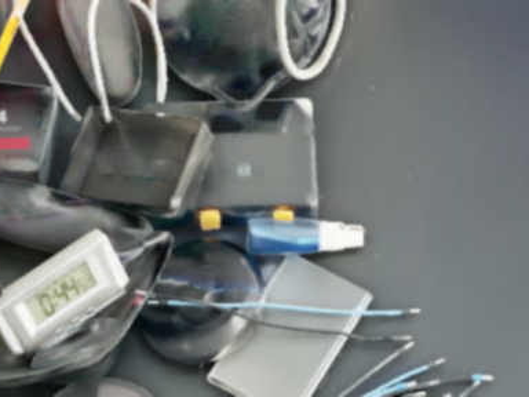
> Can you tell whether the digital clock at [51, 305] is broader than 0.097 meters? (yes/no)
no
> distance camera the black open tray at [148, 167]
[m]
Estimated at 1.97 meters.
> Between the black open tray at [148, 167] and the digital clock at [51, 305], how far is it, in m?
Roughly 0.15 meters.
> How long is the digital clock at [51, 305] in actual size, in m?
It's 0.11 meters long.
